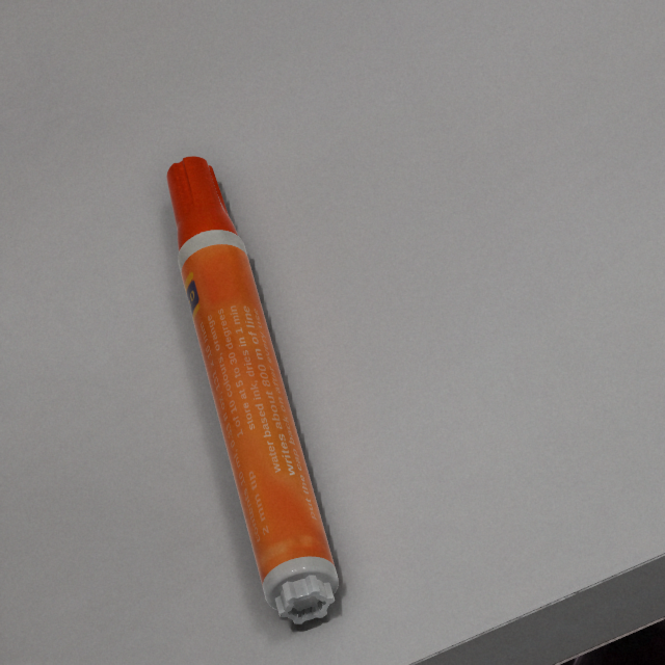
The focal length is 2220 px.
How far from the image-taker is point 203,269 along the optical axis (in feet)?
1.689

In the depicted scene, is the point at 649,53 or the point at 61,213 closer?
the point at 649,53

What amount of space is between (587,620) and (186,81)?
0.636 feet

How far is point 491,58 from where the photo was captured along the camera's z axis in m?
0.543

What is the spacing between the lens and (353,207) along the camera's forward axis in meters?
0.532

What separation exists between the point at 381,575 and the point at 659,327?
0.081 m

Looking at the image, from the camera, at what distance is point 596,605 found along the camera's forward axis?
18.00 inches

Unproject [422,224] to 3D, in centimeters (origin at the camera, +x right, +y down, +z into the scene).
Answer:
(2.1, -2.5, 52.1)

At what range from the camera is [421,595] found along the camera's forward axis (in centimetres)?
46.3

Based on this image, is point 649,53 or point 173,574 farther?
point 649,53

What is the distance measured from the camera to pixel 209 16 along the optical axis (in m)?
0.589

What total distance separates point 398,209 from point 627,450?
93 mm

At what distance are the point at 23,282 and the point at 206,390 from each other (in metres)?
0.069

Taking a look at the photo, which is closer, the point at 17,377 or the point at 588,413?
the point at 588,413

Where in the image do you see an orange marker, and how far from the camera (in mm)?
[255, 425], 484 mm

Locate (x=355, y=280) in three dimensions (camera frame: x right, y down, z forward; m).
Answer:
(0.005, -0.012, 0.519)

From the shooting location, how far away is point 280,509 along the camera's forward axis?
0.469 metres

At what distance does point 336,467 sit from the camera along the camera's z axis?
0.490 metres
